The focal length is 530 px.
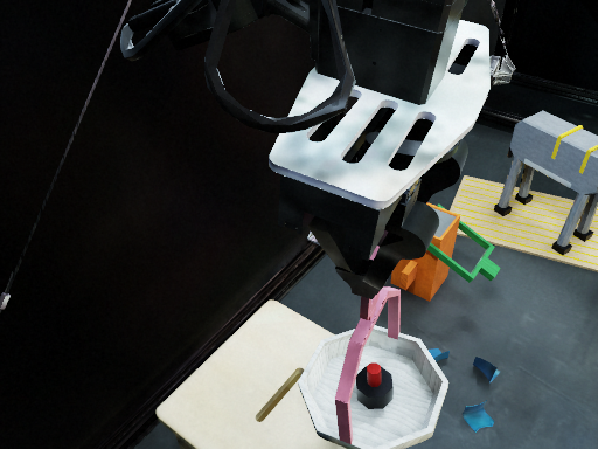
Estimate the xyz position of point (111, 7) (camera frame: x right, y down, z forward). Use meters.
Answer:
(-0.124, -0.144, 0.354)

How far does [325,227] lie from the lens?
231 millimetres

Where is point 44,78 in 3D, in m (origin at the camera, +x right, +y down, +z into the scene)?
(-0.159, -0.091, 0.335)

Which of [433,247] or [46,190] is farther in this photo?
[433,247]

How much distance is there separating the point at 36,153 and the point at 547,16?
96.8cm

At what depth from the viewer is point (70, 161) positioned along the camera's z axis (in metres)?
0.372

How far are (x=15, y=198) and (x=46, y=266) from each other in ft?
0.202

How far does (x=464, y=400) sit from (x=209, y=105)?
389 millimetres

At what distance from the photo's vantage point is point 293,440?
41.2cm

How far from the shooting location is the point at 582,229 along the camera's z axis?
715mm

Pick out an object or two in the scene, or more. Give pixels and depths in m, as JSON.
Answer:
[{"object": "toy animal", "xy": [578, 163], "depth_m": 0.640}, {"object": "orange open box", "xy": [407, 271], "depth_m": 0.619}, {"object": "weight", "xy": [381, 388], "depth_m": 0.349}, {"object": "octagonal container", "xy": [338, 367], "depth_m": 0.383}]

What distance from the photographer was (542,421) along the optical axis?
0.533 m

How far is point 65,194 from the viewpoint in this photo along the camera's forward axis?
1.245ft

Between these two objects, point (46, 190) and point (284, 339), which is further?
point (284, 339)

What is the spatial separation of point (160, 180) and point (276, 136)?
0.157 metres

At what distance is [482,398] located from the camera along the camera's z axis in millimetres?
554

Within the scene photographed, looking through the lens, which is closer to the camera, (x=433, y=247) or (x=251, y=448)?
(x=251, y=448)

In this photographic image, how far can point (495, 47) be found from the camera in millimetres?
1060
